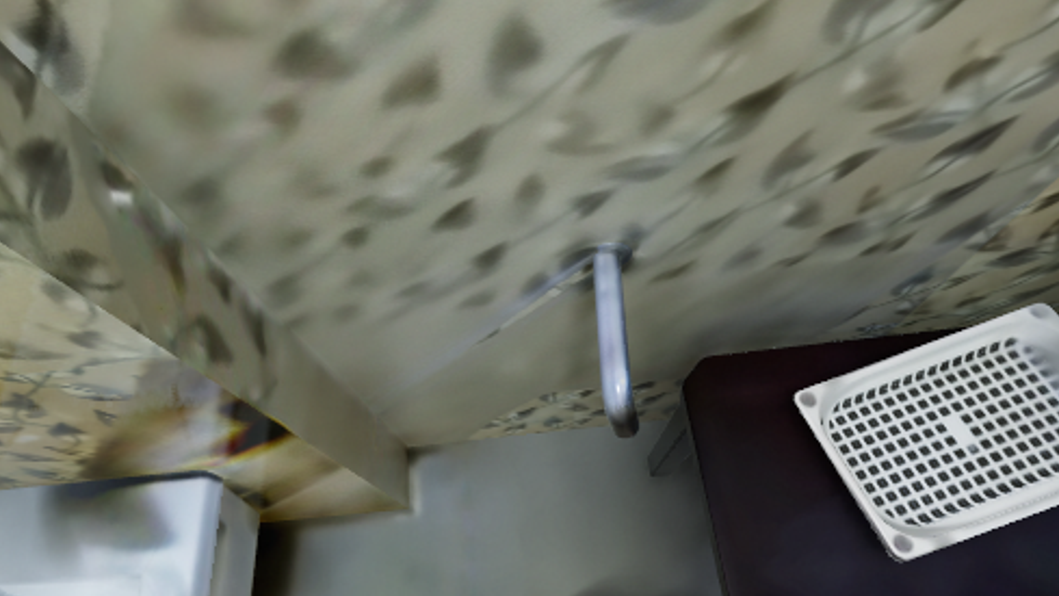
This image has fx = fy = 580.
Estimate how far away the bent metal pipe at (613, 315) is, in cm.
58.9
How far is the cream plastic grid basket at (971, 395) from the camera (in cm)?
53.6
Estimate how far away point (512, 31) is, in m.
0.37
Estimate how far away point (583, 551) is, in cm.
106.6
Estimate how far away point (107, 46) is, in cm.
36.2
